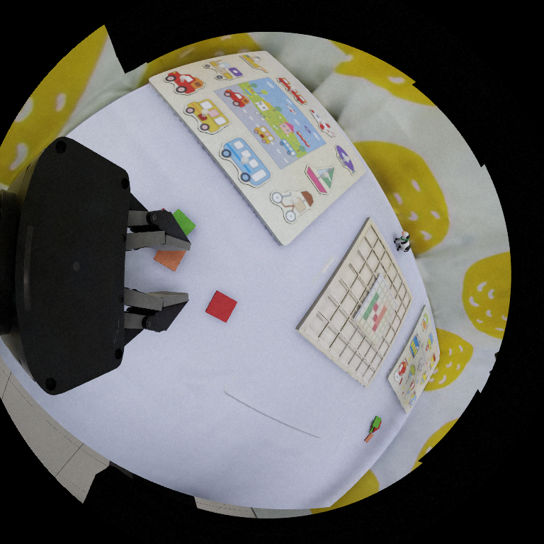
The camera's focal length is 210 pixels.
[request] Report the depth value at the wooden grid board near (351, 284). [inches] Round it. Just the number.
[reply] 11
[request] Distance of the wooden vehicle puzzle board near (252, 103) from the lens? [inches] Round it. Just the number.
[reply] 8
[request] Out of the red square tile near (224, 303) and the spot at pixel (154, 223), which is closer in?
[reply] spot at pixel (154, 223)
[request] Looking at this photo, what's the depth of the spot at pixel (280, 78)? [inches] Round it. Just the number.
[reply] 9
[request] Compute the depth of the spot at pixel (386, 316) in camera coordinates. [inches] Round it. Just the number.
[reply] 13
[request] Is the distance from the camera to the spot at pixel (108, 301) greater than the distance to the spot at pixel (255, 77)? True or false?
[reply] false
